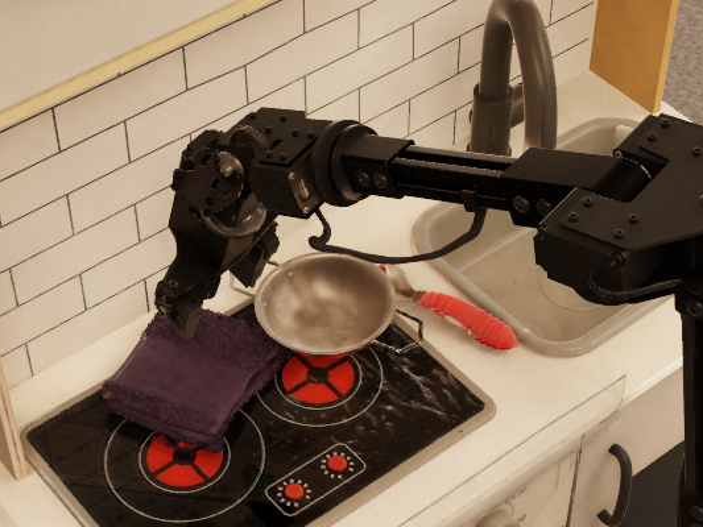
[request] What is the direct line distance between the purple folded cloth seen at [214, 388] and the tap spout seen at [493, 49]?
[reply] 1.1ft or so.
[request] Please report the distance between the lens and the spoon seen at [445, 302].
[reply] Roughly 4.0ft from the viewpoint.
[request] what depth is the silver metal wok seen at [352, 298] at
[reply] 4.0ft or so.
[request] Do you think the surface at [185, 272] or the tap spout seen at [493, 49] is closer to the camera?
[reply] Closer: the surface at [185, 272]
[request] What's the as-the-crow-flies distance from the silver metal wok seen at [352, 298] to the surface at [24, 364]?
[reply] Roughly 0.8ft.
